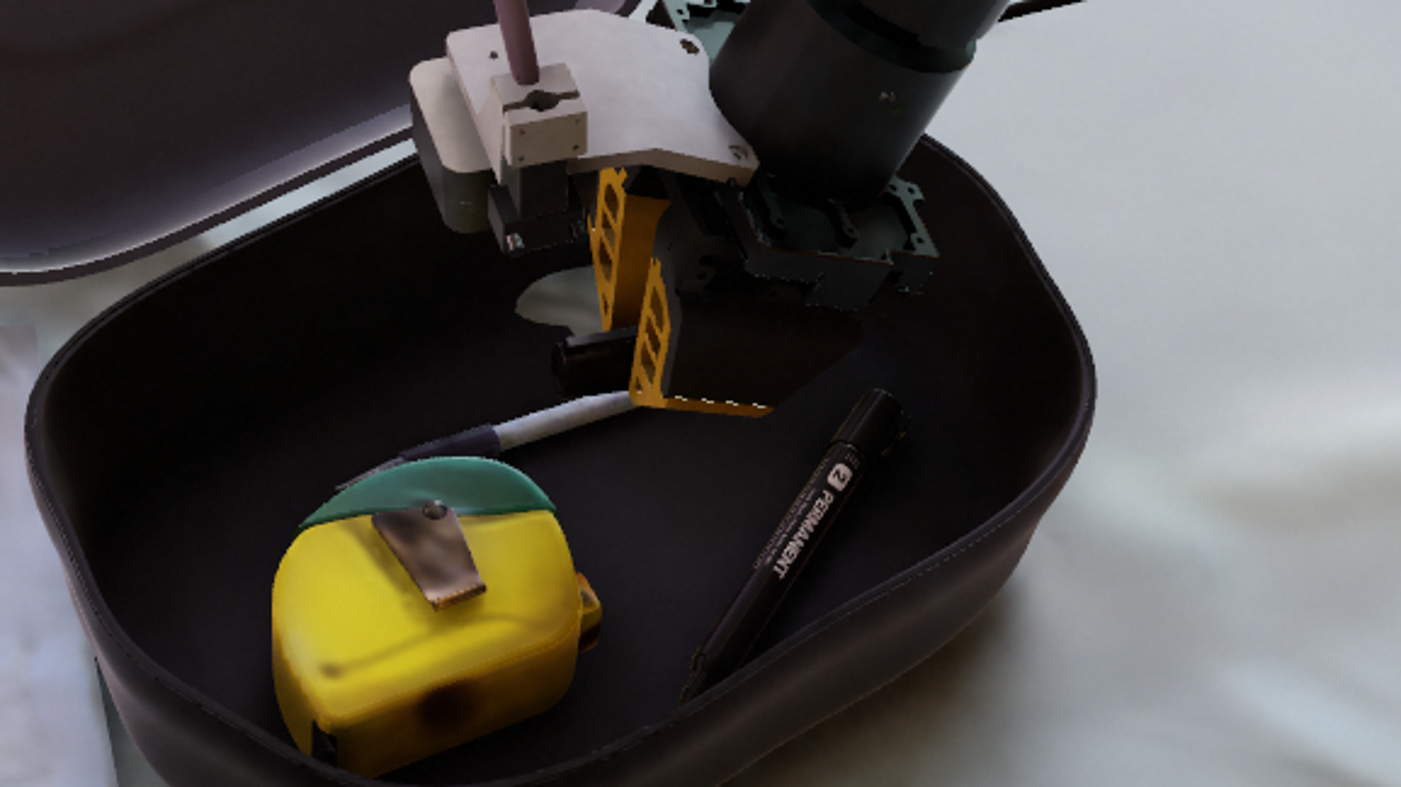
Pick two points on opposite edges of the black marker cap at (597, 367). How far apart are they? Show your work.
Real span ~ 1.8 cm
Edge pixels: (592, 332), (602, 395)
Apparent span = sqrt((602 - 592)**2 + (395 - 332)**2) = 64 px
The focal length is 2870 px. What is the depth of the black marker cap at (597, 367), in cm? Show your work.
Depth = focal length * real span / apparent span = 2870 * 1.8 / 64 = 80.7 cm
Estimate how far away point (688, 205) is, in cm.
74.7
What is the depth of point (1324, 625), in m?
0.87
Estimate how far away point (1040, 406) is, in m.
0.85
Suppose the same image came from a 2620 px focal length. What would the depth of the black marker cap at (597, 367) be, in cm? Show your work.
Depth = focal length * real span / apparent span = 2620 * 1.8 / 64 = 73.7 cm
